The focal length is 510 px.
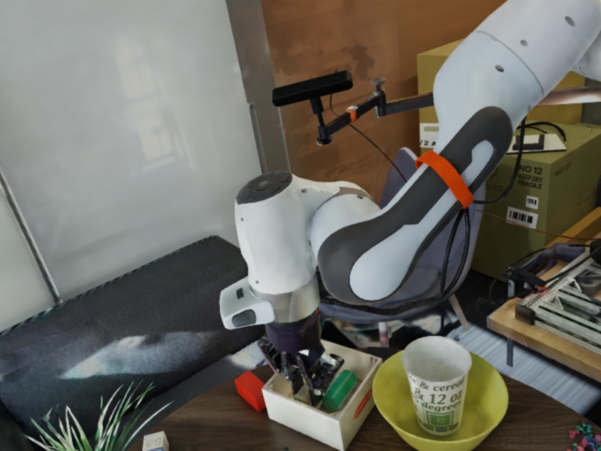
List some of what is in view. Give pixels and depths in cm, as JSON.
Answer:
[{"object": "potted plant", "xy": [117, 445], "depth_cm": 136.8}, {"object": "green cylinder block", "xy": [336, 394], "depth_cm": 75.8}, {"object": "red block", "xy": [254, 394], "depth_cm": 78.4}, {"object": "paper cup", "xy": [437, 369], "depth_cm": 72.8}]

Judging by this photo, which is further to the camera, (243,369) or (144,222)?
(144,222)

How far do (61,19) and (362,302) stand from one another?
1522 mm

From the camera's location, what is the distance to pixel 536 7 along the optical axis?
0.533 meters

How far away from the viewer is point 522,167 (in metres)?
2.354

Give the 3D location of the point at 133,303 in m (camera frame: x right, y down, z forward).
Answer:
(-0.546, 0.254, 1.644)

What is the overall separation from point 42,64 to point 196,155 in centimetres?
62.7

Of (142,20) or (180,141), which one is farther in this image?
(180,141)

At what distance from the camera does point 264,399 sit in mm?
757

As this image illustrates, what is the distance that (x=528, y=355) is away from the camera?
2.228 metres

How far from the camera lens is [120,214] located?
1.888 m

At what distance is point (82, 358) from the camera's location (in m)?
1.543

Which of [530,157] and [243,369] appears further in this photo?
[530,157]

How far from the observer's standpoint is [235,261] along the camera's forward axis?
1.822 m

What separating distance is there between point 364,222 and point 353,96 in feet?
6.632

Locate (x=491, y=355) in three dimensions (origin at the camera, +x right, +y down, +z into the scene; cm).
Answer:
(83.7, 57.0, 226.0)

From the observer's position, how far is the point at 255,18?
200.6cm

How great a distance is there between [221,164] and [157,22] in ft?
1.933
